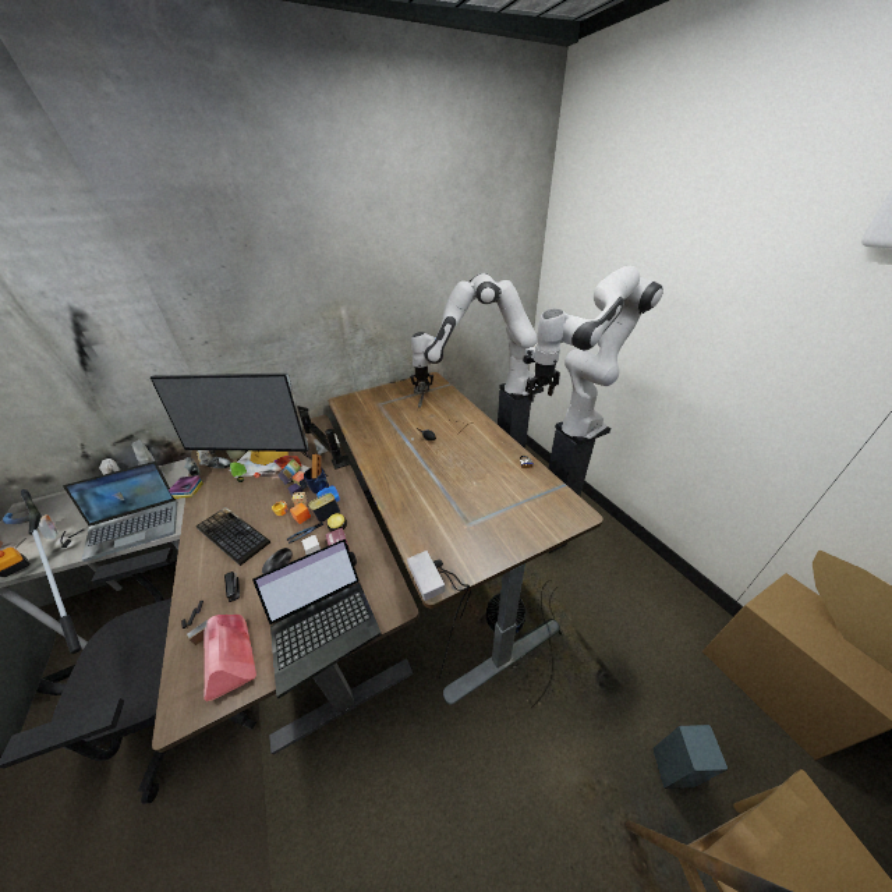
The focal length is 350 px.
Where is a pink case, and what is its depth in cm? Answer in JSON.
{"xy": [233, 650], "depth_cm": 100.4}
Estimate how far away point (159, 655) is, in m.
1.343
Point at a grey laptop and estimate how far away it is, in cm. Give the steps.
Position in the image: (95, 494)
Endpoints: (114, 472), (134, 546)
Span in pixels = √((134 - 114)² + (546 - 472)²) = 77 px
True span ≈ 34.7 cm
Depth = focal length × true span / span in pixels = 350 × 34.7 / 77 = 157.7 cm
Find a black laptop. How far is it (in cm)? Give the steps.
Position in the image: (336, 615)
Endpoints: (289, 563), (330, 667)
Span in pixels = √((330 - 289)² + (667 - 563)²) = 112 px
True span ≈ 33.3 cm
Depth = focal length × true span / span in pixels = 350 × 33.3 / 112 = 104.1 cm
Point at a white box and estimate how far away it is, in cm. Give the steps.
Position in the image: (420, 565)
Endpoints: (416, 554), (436, 596)
Span in pixels = √((436 - 416)² + (596 - 554)²) = 47 px
True span ≈ 14.5 cm
Depth = focal length × true span / span in pixels = 350 × 14.5 / 47 = 108.0 cm
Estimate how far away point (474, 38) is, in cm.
153.6
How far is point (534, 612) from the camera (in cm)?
190.5
